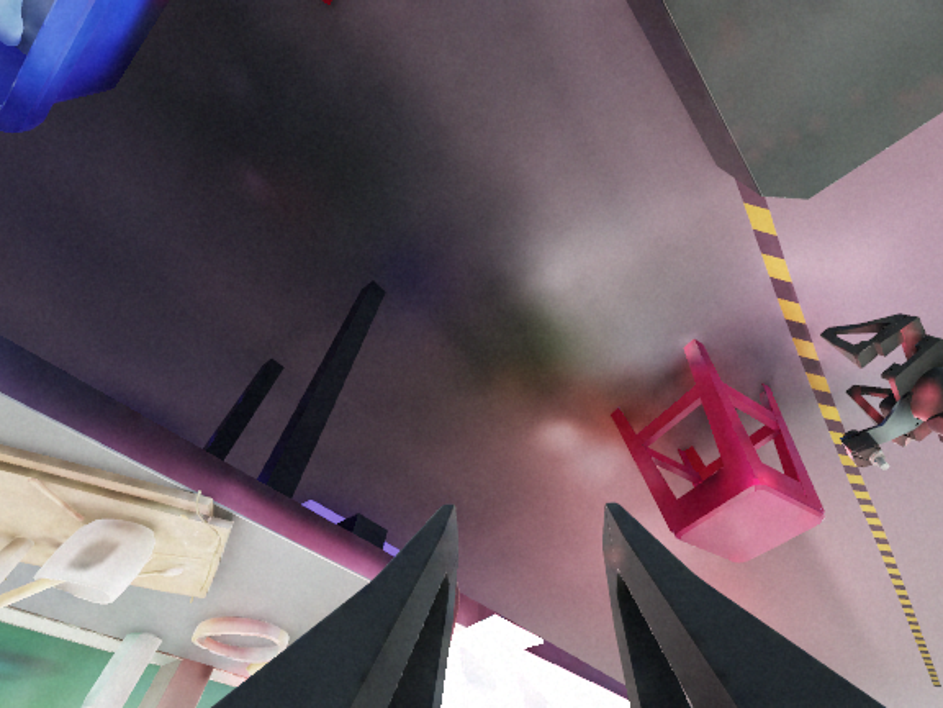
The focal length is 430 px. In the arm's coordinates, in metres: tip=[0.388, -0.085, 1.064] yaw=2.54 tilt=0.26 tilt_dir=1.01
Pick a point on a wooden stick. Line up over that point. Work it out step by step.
Wooden stick: at (10, 595)
Going straight down, the gripper lands at: (510, 82)
Offset right in the picture ~ -0.293 m
Offset up in the picture ~ -0.154 m
Picture right, in the arm's axes = (cos(yaw), sin(yaw)) = (cos(2.54), sin(2.54)) = (-0.824, 0.566)
Picture up, in the arm's axes = (-sin(yaw), cos(yaw)) = (-0.566, -0.824)
Move = offset right * picture right + offset up * picture up = -0.293 * (-0.824, 0.566) + (-0.154) * (-0.566, -0.824) = (0.329, -0.039) m
Goal = tip + move = (0.388, -0.085) + (0.329, -0.039) = (0.717, -0.124) m
Length of the move = sqrt(0.329**2 + (-0.039)**2) = 0.331 m
Lined up already (within 0.02 m)? 0.331 >= 0.02, so no
